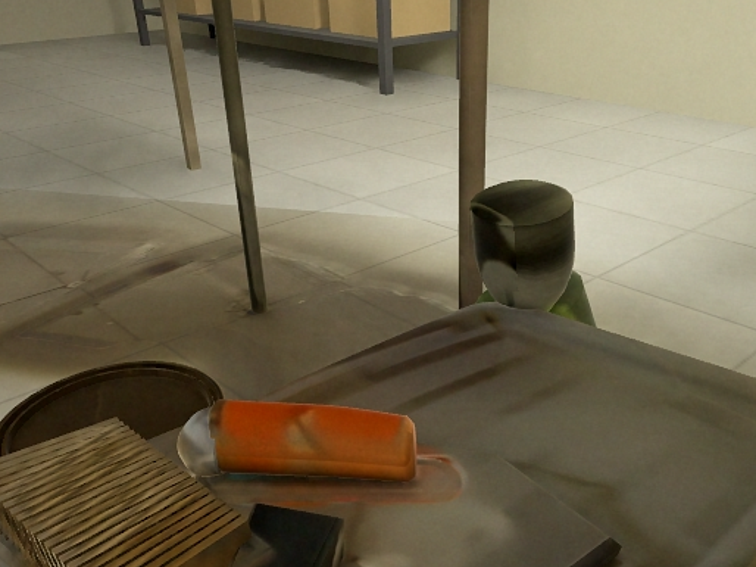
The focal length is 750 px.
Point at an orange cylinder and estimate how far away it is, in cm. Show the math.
Location: (333, 439)
Edges: (210, 435), (416, 446)
Apparent size = √((416 − 210)² + (446 − 435)²) = 206 px
Real size ≈ 11.4 cm
Distance from the camera = focal length × real size ÷ apparent size = 750 × 11.4 ÷ 206 = 41.5 cm
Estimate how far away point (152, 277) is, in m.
1.264
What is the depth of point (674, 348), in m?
1.042
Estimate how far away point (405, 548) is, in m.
0.388
